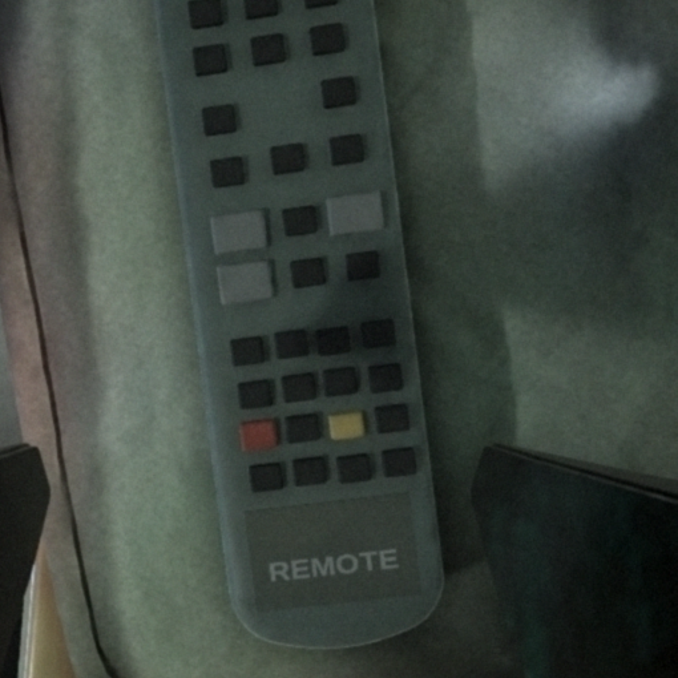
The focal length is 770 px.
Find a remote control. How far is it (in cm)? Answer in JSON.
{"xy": [346, 325], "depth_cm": 15.5}
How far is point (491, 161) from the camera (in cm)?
17.3
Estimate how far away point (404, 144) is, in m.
0.174
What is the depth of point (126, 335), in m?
0.178
